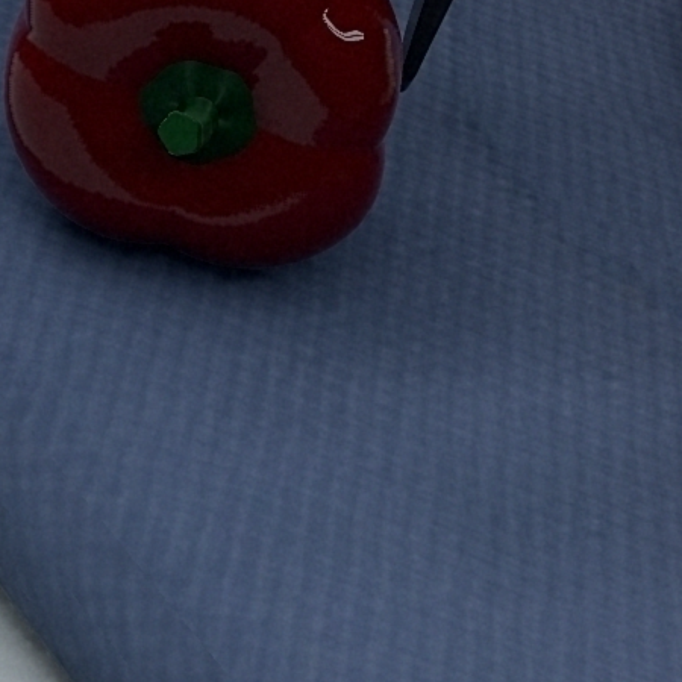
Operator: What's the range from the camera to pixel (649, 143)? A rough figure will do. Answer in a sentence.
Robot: It's roughly 26 inches from the lens.
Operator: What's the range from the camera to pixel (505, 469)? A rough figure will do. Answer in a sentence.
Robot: It's roughly 22 inches from the lens.
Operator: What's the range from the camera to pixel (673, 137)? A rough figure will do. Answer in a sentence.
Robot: It's roughly 27 inches from the lens.
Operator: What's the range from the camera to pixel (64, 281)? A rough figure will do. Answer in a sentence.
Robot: It's roughly 22 inches from the lens.
